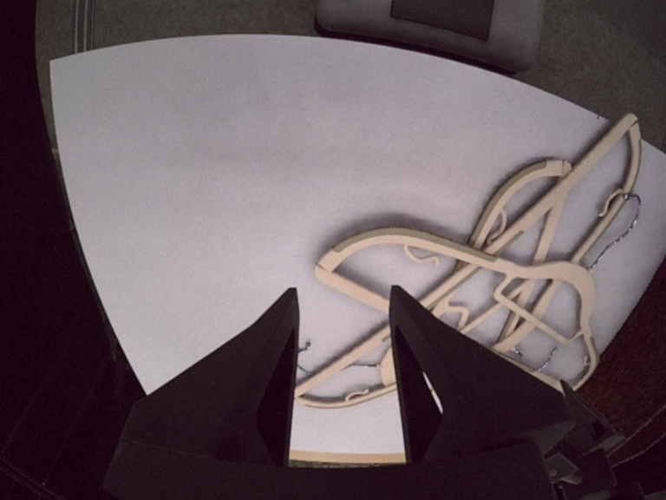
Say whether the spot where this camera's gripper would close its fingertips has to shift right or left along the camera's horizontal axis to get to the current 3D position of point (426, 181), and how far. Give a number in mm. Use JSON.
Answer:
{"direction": "right", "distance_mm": 57}

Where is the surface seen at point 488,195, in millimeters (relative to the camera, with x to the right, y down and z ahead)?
(109, -38, 205)

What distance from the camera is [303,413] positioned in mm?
359

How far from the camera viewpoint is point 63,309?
0.944 meters

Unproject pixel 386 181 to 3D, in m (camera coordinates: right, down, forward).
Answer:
(0.034, -0.044, 0.202)

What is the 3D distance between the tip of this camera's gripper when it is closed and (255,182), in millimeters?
118

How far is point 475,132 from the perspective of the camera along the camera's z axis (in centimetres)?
18.2

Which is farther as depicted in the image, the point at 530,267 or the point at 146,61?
the point at 530,267

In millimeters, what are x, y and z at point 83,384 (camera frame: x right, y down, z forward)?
(-1146, 620, 1082)

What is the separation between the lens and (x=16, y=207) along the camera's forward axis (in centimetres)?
65.7

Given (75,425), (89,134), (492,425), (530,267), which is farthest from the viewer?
(75,425)

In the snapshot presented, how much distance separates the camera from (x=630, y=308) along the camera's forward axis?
272mm

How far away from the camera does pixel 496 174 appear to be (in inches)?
7.75

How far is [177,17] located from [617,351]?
1110 millimetres

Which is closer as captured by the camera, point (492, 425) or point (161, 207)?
point (492, 425)

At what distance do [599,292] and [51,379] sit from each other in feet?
5.217

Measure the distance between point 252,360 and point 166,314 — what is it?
0.829 ft

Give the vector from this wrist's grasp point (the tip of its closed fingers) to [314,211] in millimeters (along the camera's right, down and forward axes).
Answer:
(-17, -44, 96)

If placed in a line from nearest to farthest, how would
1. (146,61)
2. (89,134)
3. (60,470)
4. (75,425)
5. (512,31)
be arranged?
(146,61), (89,134), (512,31), (60,470), (75,425)

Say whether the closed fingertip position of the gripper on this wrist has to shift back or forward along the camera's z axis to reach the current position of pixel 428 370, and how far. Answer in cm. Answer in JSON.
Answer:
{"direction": "back", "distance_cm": 4.9}

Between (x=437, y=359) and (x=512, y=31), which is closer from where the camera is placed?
(x=437, y=359)

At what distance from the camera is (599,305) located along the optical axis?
0.875 feet

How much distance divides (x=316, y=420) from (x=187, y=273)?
9.92 inches

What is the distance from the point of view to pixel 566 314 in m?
0.271

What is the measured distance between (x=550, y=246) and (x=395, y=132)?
0.540 ft

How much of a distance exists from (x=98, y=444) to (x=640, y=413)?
1547mm

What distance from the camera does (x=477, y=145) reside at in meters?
0.187
